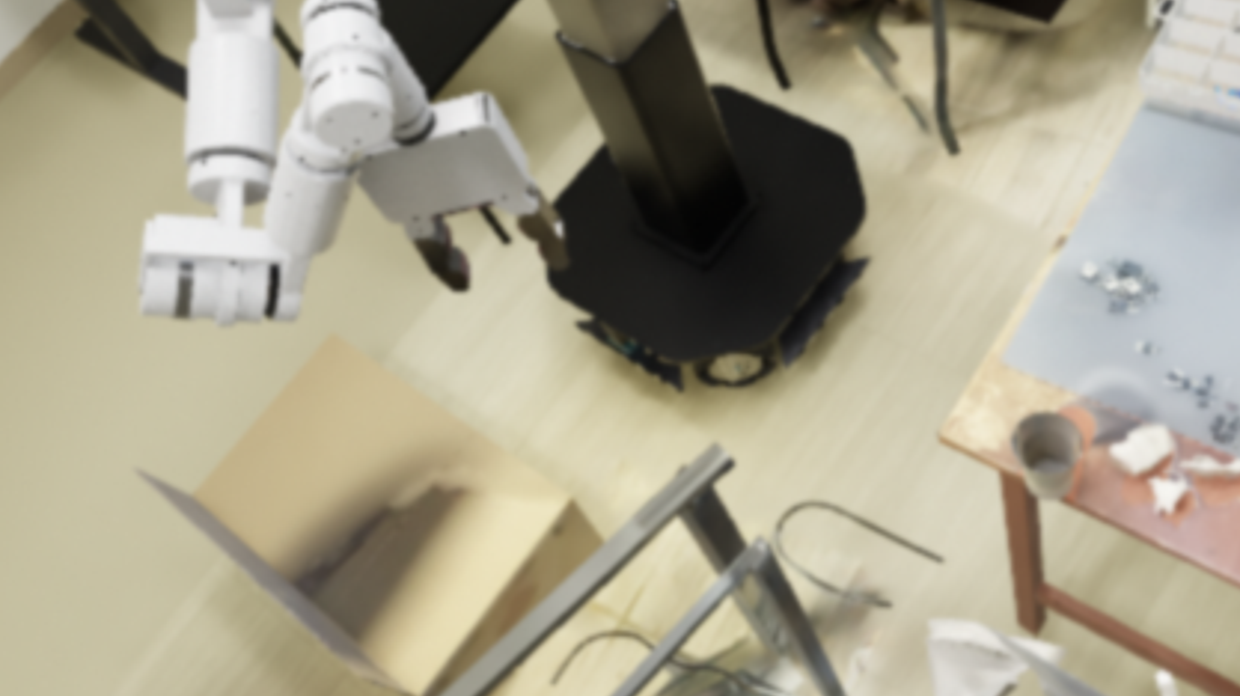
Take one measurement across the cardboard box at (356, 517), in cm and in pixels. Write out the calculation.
Physical span ≈ 43.2 cm
Endpoints: (279, 603), (452, 413)
Apparent span = √((452 - 279)² + (603 - 413)²) = 257 px
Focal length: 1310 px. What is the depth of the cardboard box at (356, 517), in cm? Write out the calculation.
Distance = focal length × physical span / apparent span = 1310 × 43.2 / 257 = 220.2 cm
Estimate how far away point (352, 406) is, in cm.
234.6
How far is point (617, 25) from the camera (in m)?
1.817
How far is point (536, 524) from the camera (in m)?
2.103
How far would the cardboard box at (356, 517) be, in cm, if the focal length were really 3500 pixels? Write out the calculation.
Distance = focal length × physical span / apparent span = 3500 × 43.2 / 257 = 588.3 cm
